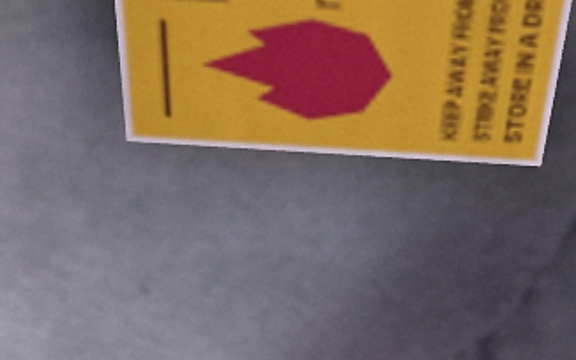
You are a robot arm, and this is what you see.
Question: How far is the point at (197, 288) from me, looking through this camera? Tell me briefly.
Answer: The point at (197, 288) has a depth from the camera of 169 mm.

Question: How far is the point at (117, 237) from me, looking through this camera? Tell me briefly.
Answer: The point at (117, 237) has a depth from the camera of 164 mm.

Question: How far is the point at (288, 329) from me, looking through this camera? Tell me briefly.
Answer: The point at (288, 329) has a depth from the camera of 173 mm.

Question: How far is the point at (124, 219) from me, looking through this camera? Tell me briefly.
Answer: The point at (124, 219) has a depth from the camera of 162 mm.

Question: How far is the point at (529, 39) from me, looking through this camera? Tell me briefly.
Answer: The point at (529, 39) has a depth from the camera of 121 mm.

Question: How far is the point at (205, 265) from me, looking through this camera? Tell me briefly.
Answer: The point at (205, 265) has a depth from the camera of 166 mm.

